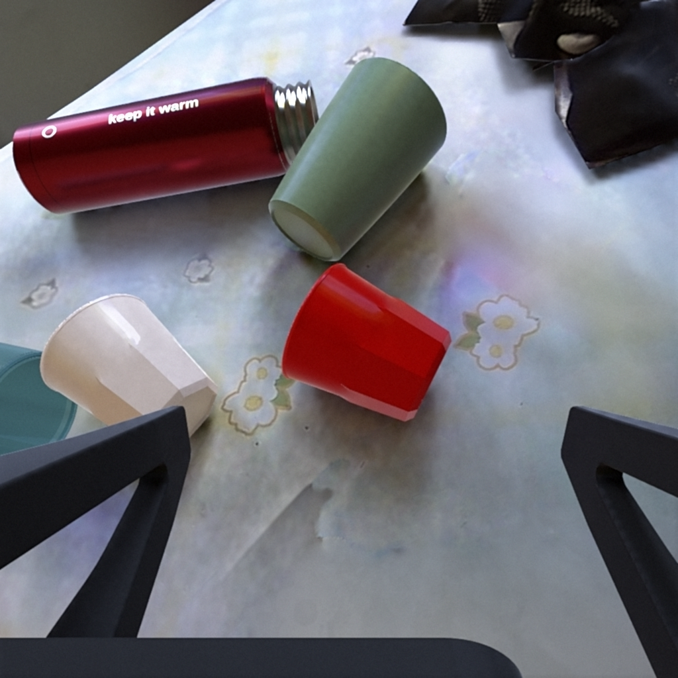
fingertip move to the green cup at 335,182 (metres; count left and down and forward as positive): +0.011, -0.045, +0.170
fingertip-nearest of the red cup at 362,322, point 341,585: red cup at 362,322
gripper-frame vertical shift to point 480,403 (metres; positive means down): +0.060
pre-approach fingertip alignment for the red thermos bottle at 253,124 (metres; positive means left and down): +0.062, -0.075
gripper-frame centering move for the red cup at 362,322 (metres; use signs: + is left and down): -0.002, +0.010
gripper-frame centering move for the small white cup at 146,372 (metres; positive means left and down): +0.100, +0.037
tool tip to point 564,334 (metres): 0.181
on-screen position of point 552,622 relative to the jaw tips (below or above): below
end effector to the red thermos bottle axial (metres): 0.222
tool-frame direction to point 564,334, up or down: down
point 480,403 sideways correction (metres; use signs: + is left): -0.064
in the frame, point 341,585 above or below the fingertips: below
